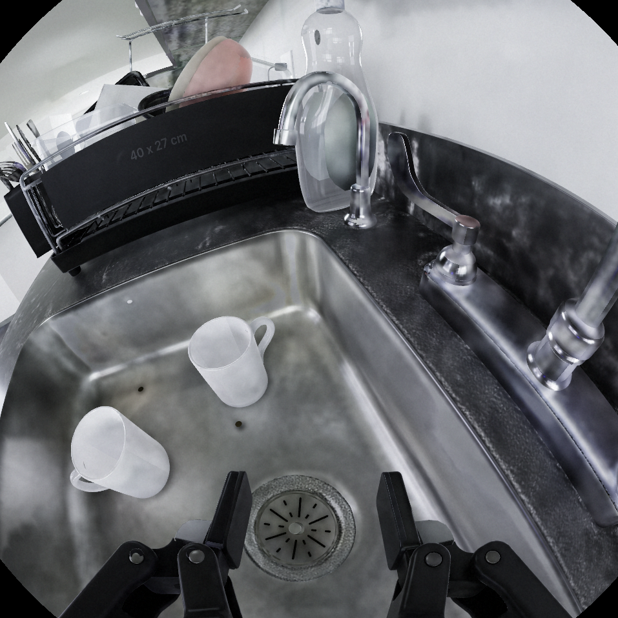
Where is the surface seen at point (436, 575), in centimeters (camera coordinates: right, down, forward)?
(3.4, 7.2, 4.4)

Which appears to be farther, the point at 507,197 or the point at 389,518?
the point at 507,197

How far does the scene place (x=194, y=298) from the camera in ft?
1.039

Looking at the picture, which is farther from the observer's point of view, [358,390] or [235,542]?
[358,390]

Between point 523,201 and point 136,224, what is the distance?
1.329 feet

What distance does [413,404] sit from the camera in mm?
187

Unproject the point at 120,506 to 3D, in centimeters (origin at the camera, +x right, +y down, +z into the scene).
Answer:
(-21.6, 22.3, 20.6)

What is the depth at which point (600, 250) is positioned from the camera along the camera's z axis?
0.105m

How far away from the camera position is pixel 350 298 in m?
0.250

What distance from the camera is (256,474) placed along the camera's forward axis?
0.809ft

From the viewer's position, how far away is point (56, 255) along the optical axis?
0.850 ft

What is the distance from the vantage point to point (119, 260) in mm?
305

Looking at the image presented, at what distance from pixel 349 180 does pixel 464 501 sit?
12.97 inches

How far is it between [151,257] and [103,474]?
0.255m

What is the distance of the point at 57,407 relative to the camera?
238mm

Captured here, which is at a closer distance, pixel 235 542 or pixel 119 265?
pixel 235 542

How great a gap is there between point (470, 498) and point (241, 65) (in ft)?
1.552
